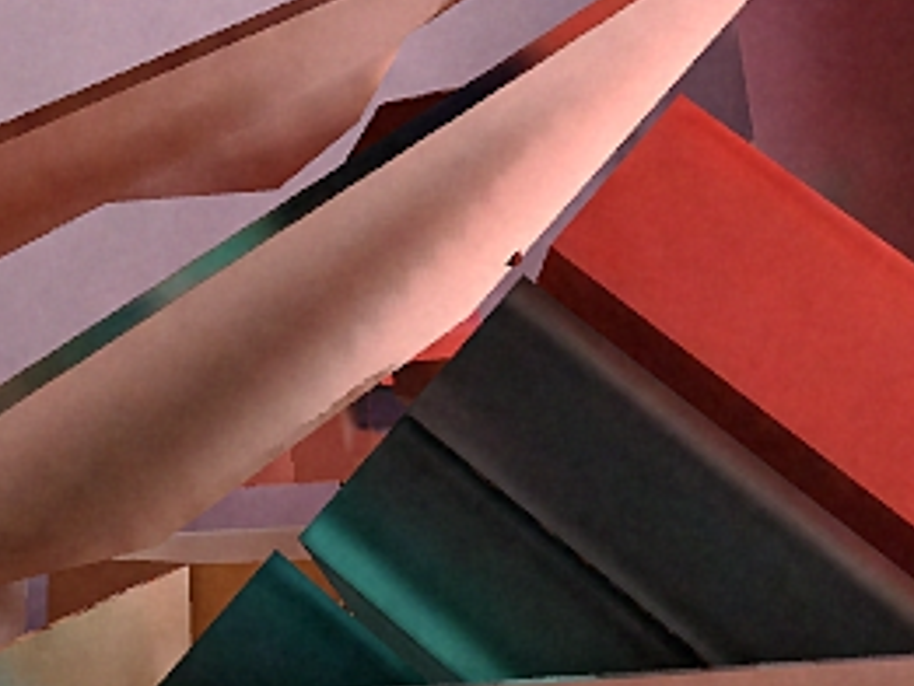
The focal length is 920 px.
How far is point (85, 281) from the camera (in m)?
1.40
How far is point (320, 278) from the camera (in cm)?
24.4
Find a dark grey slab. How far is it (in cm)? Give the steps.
Pixel: (733, 516)
Edges: (638, 608), (756, 457)
Span in the image = √((756 - 638)² + (608 - 457)²) = 192 px
Real span ≈ 4.6 cm
Depth = focal length · real span / span in the image = 920 · 4.6 / 192 = 22.0 cm
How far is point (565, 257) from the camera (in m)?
0.23
